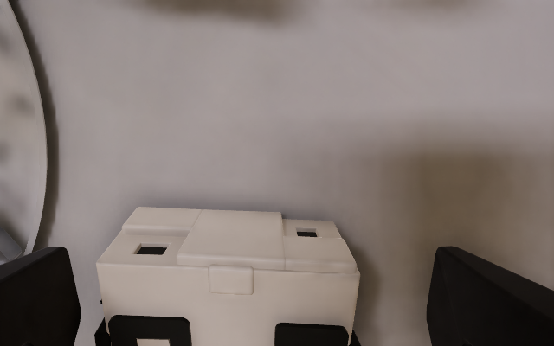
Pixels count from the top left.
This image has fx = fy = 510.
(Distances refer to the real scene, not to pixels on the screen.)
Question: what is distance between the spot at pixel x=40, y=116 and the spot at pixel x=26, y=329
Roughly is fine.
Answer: 4 cm

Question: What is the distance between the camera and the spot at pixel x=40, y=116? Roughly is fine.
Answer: 9 cm

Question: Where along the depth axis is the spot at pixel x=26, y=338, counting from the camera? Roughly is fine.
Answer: 7 cm

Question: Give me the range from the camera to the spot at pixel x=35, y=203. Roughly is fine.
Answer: 9 cm

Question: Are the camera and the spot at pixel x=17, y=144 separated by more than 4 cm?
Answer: Yes

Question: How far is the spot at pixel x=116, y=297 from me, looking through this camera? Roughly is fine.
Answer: 8 cm

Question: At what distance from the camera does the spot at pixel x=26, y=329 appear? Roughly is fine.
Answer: 7 cm

